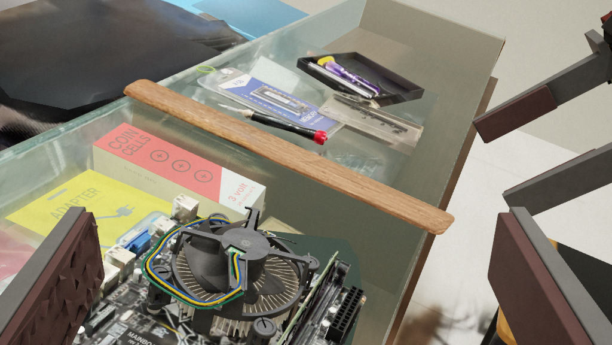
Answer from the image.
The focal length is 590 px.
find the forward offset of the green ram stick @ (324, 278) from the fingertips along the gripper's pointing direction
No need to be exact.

22 centimeters or so.

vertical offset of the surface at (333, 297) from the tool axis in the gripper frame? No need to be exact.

Go 20 centimeters down.

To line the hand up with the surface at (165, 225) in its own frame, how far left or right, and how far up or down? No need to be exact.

Move 11 centimeters left and 16 centimeters down.

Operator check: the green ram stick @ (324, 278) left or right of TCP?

From what I can see, right.

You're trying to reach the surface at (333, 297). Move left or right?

Should be right.

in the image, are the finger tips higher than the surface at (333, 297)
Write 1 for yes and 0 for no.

1.

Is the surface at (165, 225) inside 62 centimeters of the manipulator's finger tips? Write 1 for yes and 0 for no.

1

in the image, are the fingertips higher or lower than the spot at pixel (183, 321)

The fingertips are higher in the image.

